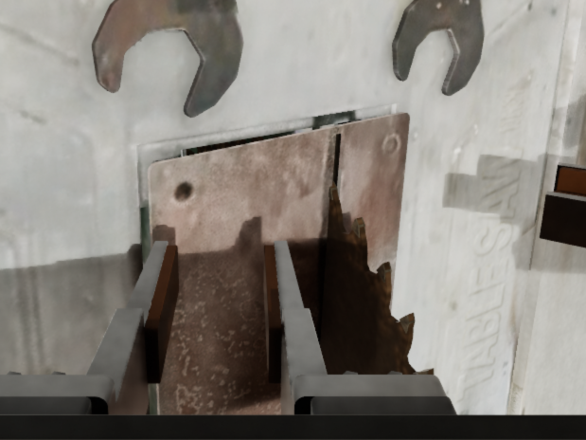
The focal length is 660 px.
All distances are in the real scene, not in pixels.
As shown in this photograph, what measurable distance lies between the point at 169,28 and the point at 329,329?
0.479ft

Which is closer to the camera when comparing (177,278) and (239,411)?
(177,278)

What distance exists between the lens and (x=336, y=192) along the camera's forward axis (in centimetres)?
27.0

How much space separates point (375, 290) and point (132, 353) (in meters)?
0.140

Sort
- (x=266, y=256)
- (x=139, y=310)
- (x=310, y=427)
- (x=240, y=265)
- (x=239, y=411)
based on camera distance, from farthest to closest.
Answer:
(x=239, y=411), (x=240, y=265), (x=266, y=256), (x=139, y=310), (x=310, y=427)

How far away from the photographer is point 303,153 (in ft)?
0.836

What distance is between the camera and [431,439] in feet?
0.333

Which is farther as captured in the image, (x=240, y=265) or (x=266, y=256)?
(x=240, y=265)

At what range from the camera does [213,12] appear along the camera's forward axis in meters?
0.217

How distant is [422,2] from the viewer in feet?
0.891

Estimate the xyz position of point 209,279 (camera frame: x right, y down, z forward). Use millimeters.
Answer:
(-31, 22, 248)

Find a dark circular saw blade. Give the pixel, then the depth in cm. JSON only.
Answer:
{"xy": [364, 302], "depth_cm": 26.7}

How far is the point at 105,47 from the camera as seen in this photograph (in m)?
0.199

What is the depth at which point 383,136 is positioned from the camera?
278 mm

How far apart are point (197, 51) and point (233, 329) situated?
11.0cm

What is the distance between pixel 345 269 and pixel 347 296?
0.036ft

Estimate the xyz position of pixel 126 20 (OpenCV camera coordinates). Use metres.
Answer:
(-0.052, -0.062, 0.200)

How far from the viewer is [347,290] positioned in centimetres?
27.4
